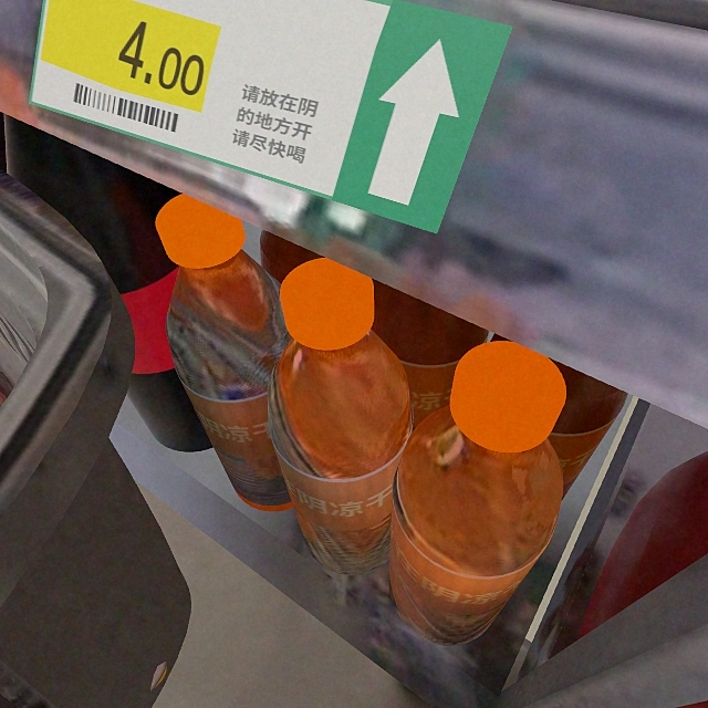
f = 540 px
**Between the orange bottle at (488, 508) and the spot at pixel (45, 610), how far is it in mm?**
197

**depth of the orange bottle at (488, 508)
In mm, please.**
210

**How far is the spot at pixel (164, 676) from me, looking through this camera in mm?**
424

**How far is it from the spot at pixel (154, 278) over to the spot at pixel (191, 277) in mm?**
65

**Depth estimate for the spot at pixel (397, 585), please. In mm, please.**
326

